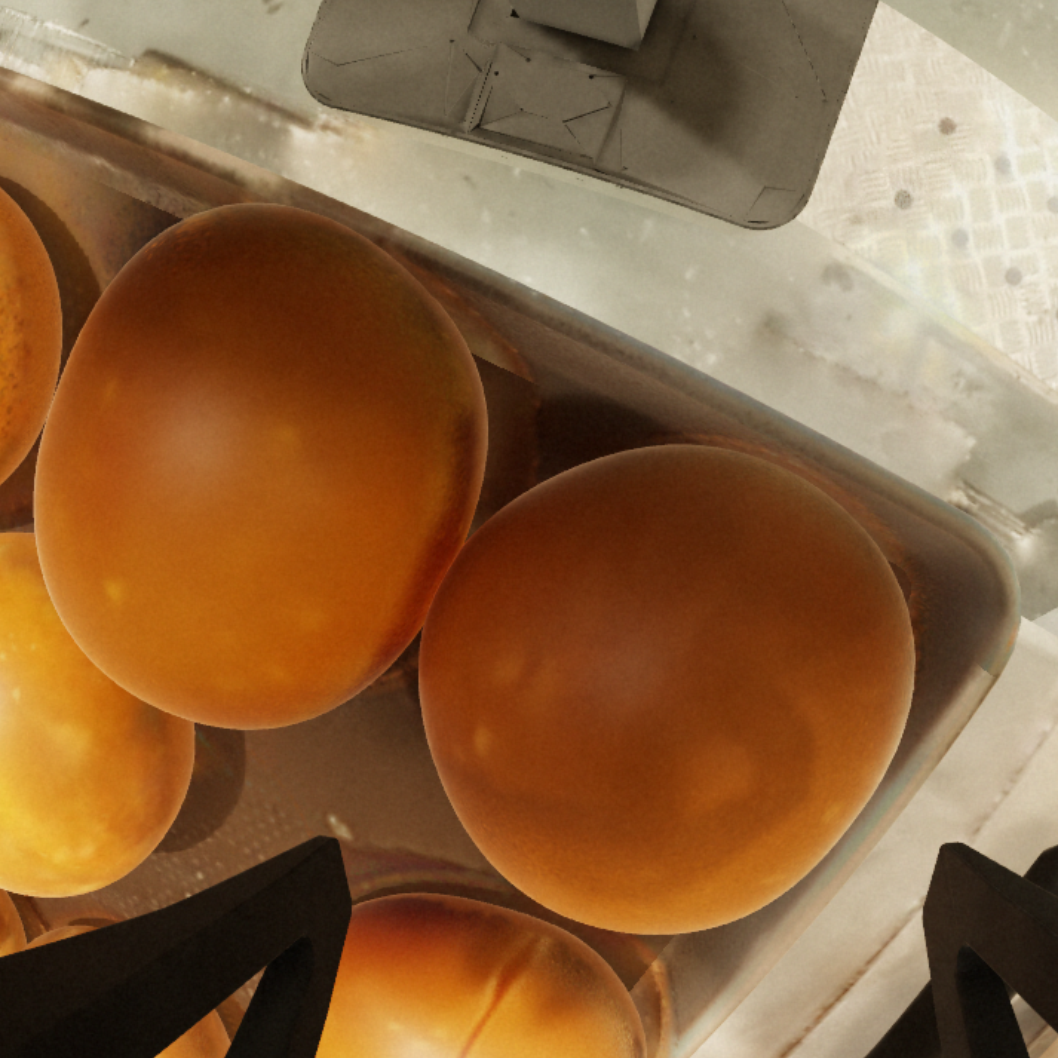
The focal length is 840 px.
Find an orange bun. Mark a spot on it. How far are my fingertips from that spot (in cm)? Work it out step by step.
Where the fingertips would meet: pixel (635, 889), depth ≈ 10.5 cm
Orange bun: pixel (644, 604), depth ≈ 12.6 cm
Forward = object depth - fingertip depth = 12.6 - 10.5 = 2.1 cm
Right of the fingertips ≈ 0.1 cm
Down from the fingertips ≈ -3.7 cm
Total distance = √(forward² + right² + down²) = √(2.1² + 0.1² + (-3.7)²) = 4.3 cm
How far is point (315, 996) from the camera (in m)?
0.091
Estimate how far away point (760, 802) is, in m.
0.127
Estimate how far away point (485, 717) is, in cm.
13.2
